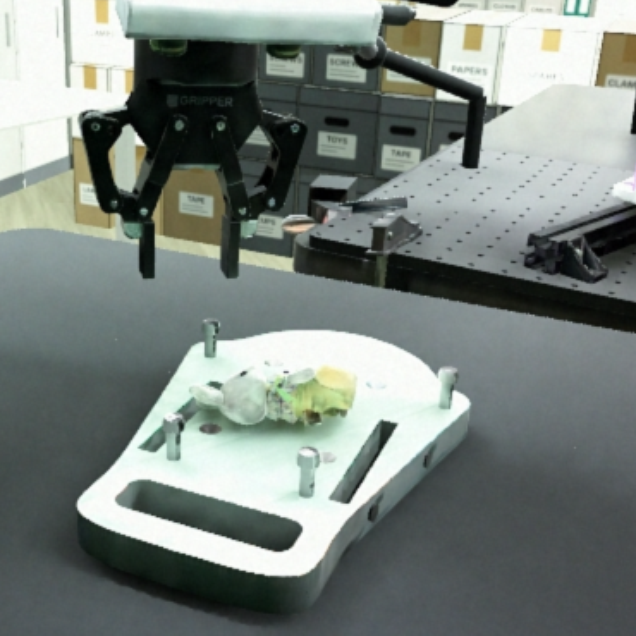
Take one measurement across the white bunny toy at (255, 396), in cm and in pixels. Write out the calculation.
True span ≈ 9.1 cm
Opposite edges: (194, 398), (355, 394)
Span in pixels = √((355 - 194)² + (398 - 394)²) = 161 px
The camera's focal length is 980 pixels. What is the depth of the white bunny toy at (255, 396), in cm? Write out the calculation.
Depth = focal length · true span / span in pixels = 980 · 9.1 / 161 = 55.4 cm
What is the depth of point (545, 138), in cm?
143.6
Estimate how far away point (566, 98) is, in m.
1.75
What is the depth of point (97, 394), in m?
0.65
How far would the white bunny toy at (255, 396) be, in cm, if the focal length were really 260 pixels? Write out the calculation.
Depth = focal length · true span / span in pixels = 260 · 9.1 / 161 = 14.7 cm
